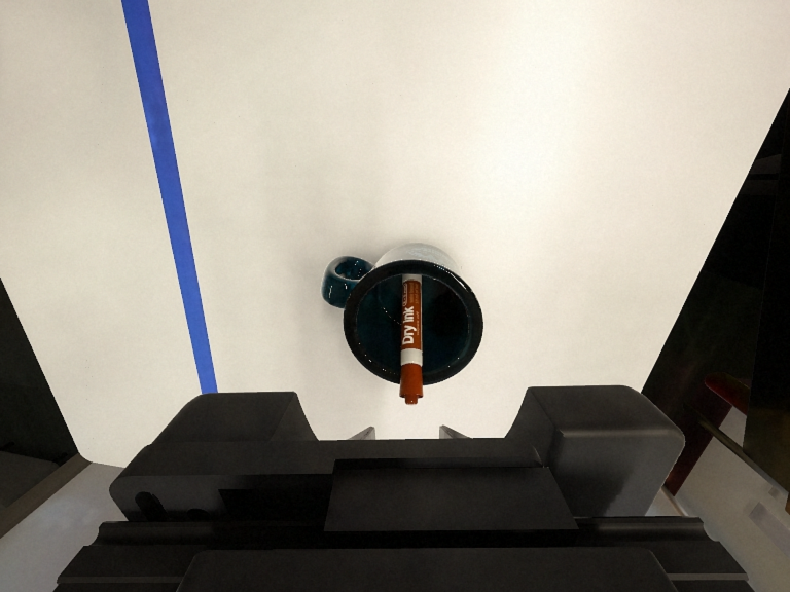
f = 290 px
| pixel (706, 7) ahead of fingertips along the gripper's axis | 161 millimeters |
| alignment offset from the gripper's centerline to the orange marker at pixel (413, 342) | right 7 millimeters; up 2 millimeters |
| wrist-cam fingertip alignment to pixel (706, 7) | right 209 millimeters; up 228 millimeters |
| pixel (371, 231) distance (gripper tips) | 190 millimeters |
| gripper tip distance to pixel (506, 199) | 213 millimeters |
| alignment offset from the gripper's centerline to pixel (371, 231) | left 31 millimeters; up 68 millimeters |
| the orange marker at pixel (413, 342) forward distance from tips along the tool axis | 82 millimeters |
